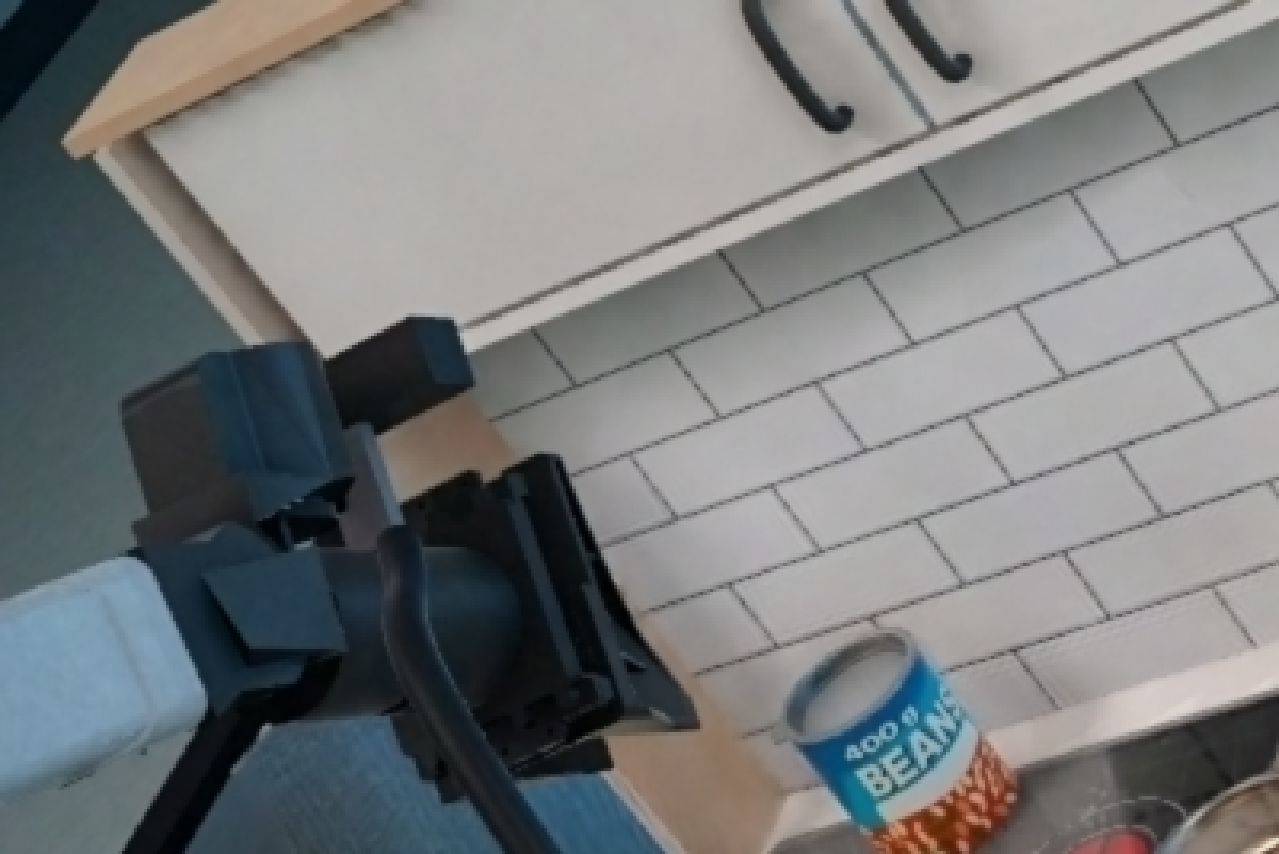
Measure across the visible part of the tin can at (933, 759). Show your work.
Physical size ≈ 6.3 cm
Opposite edges: (854, 820), (978, 726)
Apparent size = sqrt((978 - 854)^2 + (820 - 726)^2) = 156 px
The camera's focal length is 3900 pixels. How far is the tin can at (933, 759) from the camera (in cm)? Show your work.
Depth = focal length * physical size / apparent size = 3900 * 6.3 / 156 = 157.5 cm
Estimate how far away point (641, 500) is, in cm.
163.2
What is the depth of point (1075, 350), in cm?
152.1
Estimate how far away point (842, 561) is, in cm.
162.5
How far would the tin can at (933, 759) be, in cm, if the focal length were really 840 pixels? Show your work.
Depth = focal length * physical size / apparent size = 840 * 6.3 / 156 = 33.9 cm
